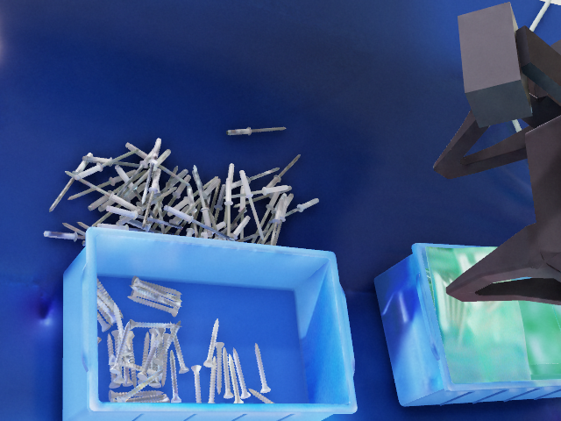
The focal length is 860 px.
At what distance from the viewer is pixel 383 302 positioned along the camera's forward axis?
557 mm

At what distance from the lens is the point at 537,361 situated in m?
0.554

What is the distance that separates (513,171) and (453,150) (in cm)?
23.6

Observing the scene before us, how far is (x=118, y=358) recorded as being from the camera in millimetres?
450

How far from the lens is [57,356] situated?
1.482 ft

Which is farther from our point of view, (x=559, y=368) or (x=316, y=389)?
(x=559, y=368)

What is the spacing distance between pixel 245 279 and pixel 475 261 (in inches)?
5.80

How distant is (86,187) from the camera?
0.502m

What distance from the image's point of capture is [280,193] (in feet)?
1.845

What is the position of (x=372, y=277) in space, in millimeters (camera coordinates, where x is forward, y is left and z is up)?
(570, -61, -45)

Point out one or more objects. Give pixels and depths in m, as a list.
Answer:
- blue bin (428, 385): 0.514 m

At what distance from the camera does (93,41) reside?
55.0 centimetres

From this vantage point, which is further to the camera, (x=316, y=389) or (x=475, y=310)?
(x=475, y=310)

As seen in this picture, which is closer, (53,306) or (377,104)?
(53,306)

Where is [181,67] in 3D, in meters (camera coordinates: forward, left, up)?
(0.573, 0.066, 0.095)

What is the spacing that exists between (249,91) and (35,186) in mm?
170

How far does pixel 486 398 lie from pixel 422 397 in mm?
56

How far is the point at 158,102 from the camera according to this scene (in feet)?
1.813
